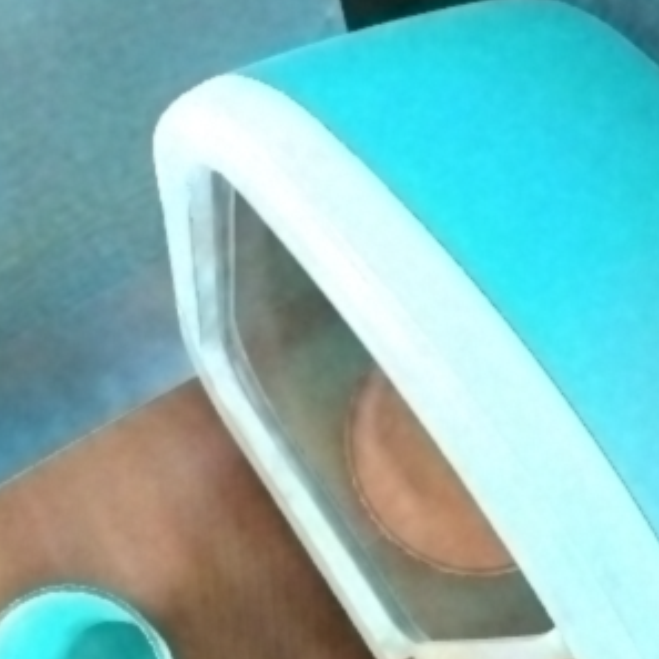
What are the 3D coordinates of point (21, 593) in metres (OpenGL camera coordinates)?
(-0.108, -0.090, -0.187)

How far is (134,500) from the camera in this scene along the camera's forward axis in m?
0.210

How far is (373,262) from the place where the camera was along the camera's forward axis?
0.084 metres

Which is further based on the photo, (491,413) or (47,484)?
(47,484)

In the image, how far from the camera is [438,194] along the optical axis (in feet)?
0.292

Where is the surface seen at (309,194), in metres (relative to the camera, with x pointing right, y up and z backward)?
(-0.002, 0.019, -0.089)

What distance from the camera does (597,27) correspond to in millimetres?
124

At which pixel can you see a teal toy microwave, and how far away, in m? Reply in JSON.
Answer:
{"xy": [580, 480], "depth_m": 0.072}

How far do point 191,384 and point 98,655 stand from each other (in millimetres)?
106

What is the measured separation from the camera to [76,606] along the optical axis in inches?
5.94

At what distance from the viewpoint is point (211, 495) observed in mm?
215

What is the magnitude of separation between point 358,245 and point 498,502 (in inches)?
1.51

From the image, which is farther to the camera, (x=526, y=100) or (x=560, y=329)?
(x=526, y=100)

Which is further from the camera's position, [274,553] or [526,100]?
[274,553]

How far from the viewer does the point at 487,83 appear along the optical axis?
105 millimetres

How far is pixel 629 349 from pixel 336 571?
0.130 metres

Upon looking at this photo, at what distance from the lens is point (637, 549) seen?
6.8 cm

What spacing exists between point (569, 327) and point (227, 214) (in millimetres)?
77
